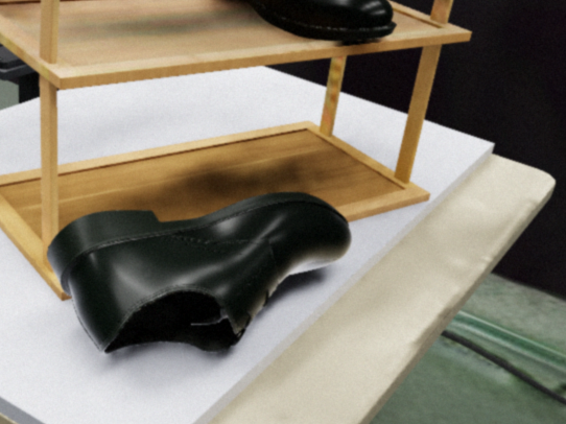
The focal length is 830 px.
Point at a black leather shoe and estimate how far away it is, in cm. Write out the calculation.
Location: (126, 262)
Edge pixels: (196, 218), (210, 352)
Size in the image = sqrt((210 - 196)^2 + (352 - 218)^2) = 135 px
Physical size ≈ 11.0 cm
Depth = focal length * physical size / size in the image = 830 * 11.0 / 135 = 67.6 cm
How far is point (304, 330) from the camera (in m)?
0.744
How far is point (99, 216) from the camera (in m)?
0.625
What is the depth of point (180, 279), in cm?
62.0
